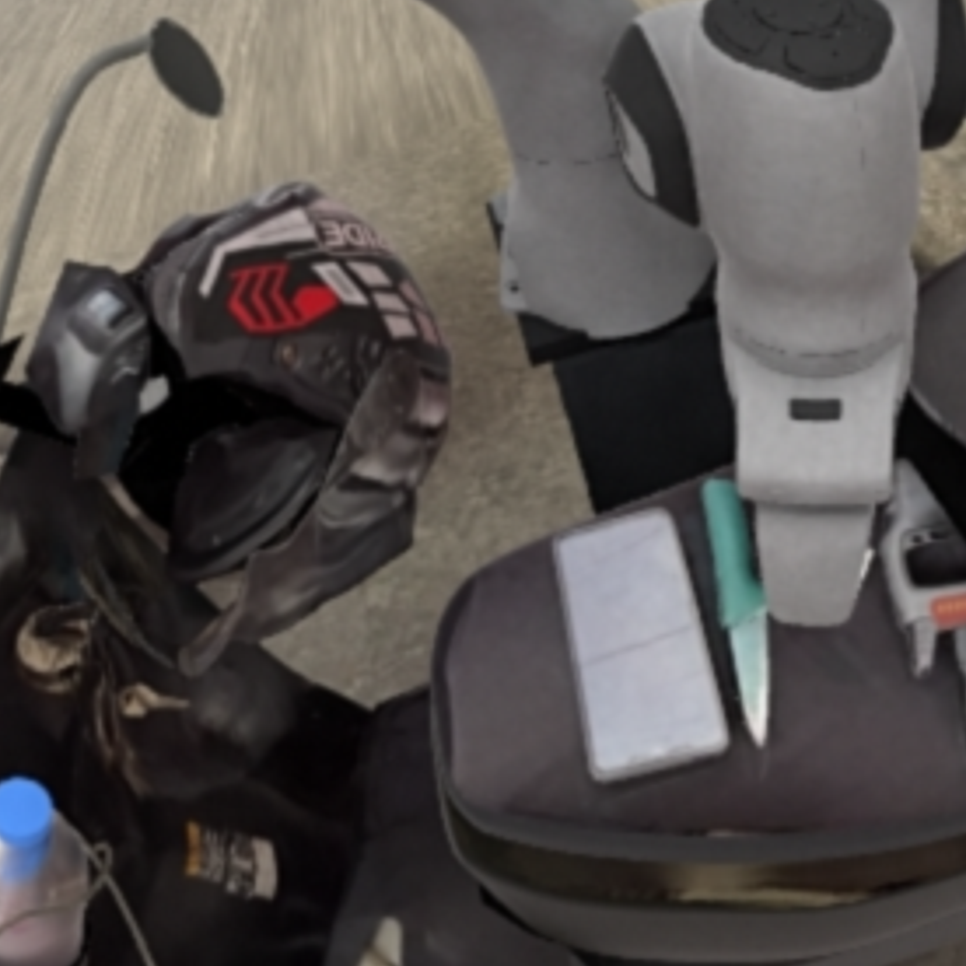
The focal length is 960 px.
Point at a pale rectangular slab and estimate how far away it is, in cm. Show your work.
Pixel: (624, 694)
Edges: (570, 660), (703, 627)
Apparent span = √((703 - 570)² + (660 - 627)²) = 137 px
Real span ≈ 7.7 cm
Depth = focal length × real span / apparent span = 960 × 7.7 / 137 = 54.0 cm
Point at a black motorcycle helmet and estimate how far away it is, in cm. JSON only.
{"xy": [239, 302], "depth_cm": 52.6}
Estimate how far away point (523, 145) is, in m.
0.596
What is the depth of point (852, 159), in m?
0.295
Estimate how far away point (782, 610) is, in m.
0.412
